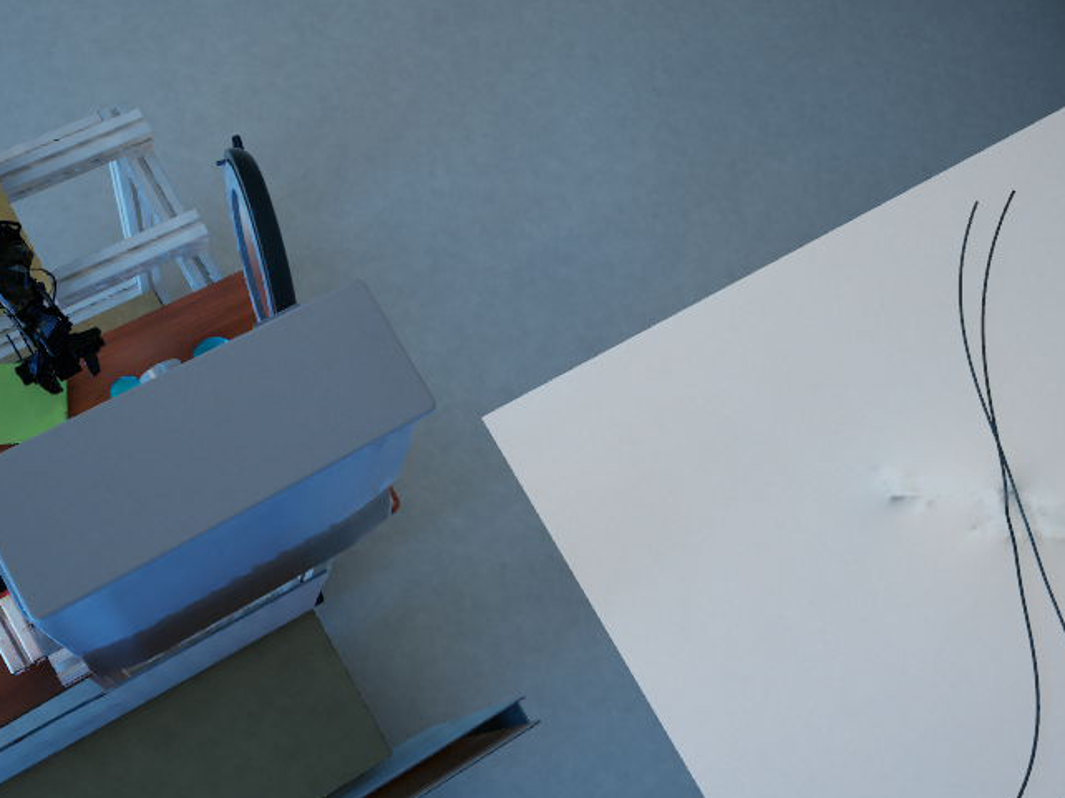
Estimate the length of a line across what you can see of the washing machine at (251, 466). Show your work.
Actual span ≈ 38.6 cm
Opposite edges: (8, 589), (423, 381)
Span in pixels = √((423 − 8)² + (589 − 381)²) = 464 px
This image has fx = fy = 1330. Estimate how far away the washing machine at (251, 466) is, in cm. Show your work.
Depth = focal length × actual span ÷ span in pixels = 1330 × 38.6 ÷ 464 = 110.6 cm
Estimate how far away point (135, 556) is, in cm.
110.1
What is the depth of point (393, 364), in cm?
119.2
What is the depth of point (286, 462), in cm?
114.8
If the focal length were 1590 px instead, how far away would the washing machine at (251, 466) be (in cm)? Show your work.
Depth = focal length × actual span ÷ span in pixels = 1590 × 38.6 ÷ 464 = 132.3 cm
